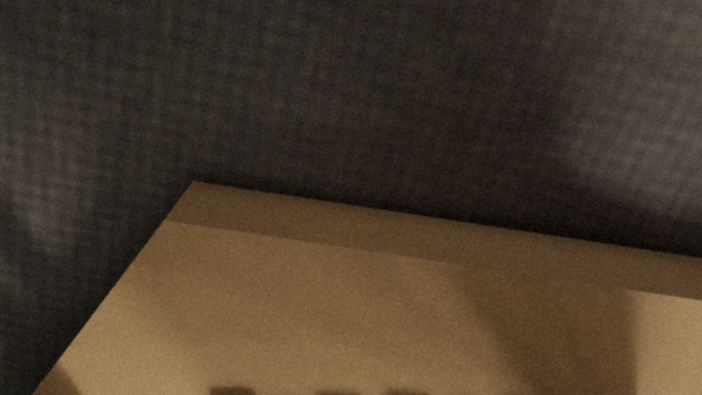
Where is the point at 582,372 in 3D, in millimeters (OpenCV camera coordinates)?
(39, 29, 87)

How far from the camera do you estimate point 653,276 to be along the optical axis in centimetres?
8.5

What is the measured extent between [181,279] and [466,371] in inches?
1.96

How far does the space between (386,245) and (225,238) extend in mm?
25

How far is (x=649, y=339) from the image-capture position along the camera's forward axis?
0.084 meters

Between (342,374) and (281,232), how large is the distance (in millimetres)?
29

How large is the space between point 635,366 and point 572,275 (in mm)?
21

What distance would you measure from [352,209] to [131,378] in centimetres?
4.9

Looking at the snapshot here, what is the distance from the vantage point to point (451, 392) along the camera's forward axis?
90 mm

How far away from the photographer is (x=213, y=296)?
0.269ft

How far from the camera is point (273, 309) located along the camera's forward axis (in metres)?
0.083

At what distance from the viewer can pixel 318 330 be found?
85mm

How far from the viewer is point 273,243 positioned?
0.078 metres

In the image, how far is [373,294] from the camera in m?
0.081

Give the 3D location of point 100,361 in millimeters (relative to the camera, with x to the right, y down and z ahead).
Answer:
(-43, 28, 88)

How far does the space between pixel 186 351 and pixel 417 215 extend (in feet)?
0.151

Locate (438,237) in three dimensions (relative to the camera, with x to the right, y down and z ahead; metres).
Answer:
(0.015, 0.007, 0.085)

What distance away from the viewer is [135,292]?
0.082 meters
